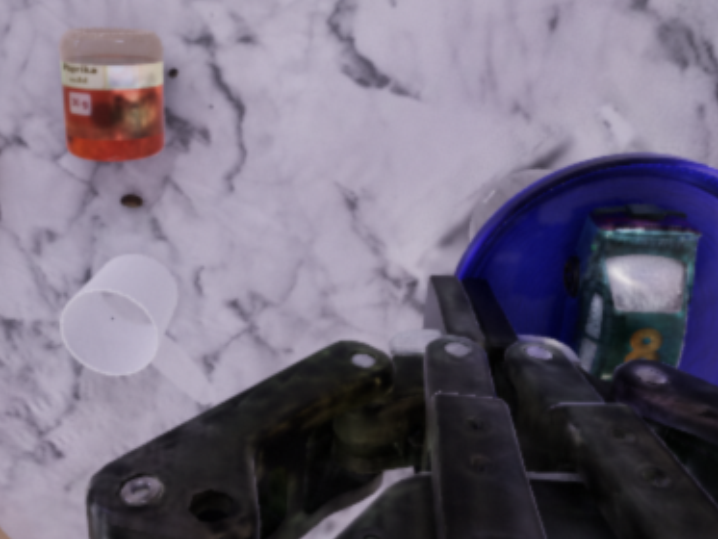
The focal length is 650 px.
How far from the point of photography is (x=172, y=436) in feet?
0.31

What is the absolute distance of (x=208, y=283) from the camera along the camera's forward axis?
1.141ft

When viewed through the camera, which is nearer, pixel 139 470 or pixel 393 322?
pixel 139 470

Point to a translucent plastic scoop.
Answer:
(108, 339)

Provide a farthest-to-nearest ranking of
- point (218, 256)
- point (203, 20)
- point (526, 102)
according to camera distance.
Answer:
1. point (218, 256)
2. point (526, 102)
3. point (203, 20)

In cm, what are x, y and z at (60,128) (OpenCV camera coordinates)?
(-14.9, -7.1, 31.2)

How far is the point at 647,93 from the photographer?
319mm

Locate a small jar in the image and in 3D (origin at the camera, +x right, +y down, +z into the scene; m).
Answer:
(99, 74), at (-0.108, -0.081, 0.261)

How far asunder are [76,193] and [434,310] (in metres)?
0.24

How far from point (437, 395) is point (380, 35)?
0.24 meters

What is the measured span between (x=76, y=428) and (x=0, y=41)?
0.723 ft

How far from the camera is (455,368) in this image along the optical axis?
0.389 ft

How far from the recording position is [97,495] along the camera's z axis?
0.08 meters

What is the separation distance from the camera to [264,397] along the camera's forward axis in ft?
0.35

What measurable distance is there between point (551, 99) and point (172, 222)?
198mm

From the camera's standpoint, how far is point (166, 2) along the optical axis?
0.29 metres

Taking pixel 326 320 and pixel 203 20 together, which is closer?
pixel 203 20

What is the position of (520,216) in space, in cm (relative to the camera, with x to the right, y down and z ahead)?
(3.9, -1.3, 16.5)

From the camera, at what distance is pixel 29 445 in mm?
384
